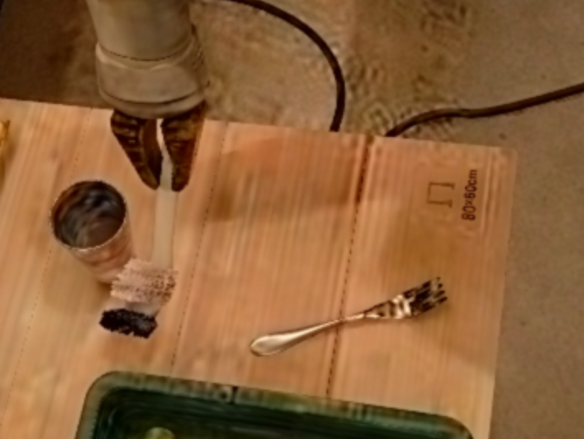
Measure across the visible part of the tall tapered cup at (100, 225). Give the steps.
Physical size ~ 7.1 cm
Edges: (71, 255), (126, 201)
Size in pixels = sqrt((126 - 71)**2 + (255 - 201)**2) = 77 px
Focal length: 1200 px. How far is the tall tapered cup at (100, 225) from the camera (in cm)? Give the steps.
Depth = focal length * physical size / size in pixels = 1200 * 7.1 / 77 = 110.6 cm
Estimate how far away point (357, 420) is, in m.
1.02
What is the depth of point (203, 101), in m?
1.07
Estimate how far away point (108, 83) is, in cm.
101.1
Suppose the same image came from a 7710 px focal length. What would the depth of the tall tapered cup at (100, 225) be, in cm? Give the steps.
Depth = focal length * physical size / size in pixels = 7710 * 7.1 / 77 = 710.9 cm
